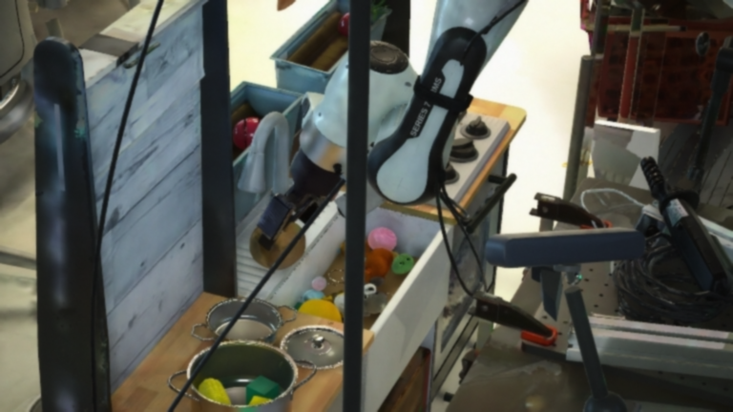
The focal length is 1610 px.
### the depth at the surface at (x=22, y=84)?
approximately 2.94 meters

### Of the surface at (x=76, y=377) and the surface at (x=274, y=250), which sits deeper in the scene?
the surface at (x=274, y=250)

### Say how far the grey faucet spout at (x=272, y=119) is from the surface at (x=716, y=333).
approximately 0.68 meters

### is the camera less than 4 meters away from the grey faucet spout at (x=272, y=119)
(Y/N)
Y

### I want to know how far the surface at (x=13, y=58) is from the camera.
approximately 2.89 meters

